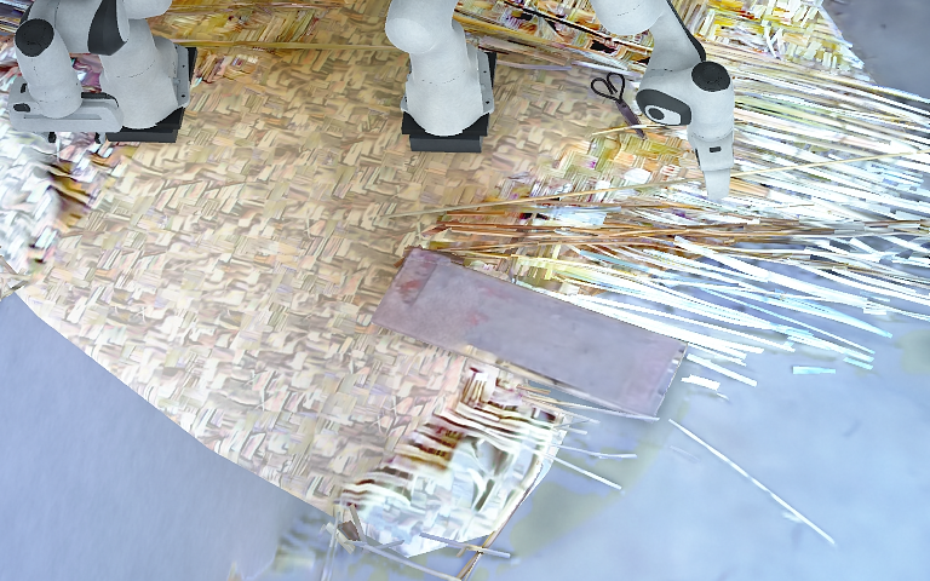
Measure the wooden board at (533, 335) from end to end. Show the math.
Real span ≈ 56.7 cm
Opposite edges: (389, 285), (670, 383)
Apparent span = √((670 − 389)² + (383 − 285)²) = 298 px
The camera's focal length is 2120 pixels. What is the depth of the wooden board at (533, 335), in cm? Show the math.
Distance = focal length × real span ÷ apparent span = 2120 × 56.7 ÷ 298 = 403.4 cm
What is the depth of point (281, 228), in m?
4.129
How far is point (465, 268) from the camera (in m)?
4.000
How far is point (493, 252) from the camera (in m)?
4.028
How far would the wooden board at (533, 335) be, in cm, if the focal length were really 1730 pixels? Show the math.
Distance = focal length × real span ÷ apparent span = 1730 × 56.7 ÷ 298 = 329.2 cm
